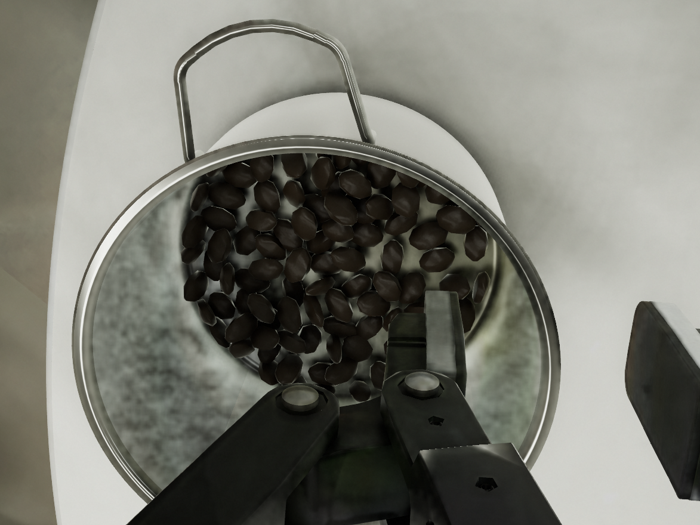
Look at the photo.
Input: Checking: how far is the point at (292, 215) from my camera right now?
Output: The point at (292, 215) appears at a camera distance of 0.208 metres.
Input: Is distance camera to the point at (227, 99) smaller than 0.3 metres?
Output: yep
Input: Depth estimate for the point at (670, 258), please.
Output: From the viewpoint of this photo, the point at (670, 258) is 0.212 metres away.
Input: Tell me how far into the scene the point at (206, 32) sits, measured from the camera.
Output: The point at (206, 32) appears at a camera distance of 0.199 metres.
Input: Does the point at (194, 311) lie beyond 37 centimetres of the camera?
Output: nope
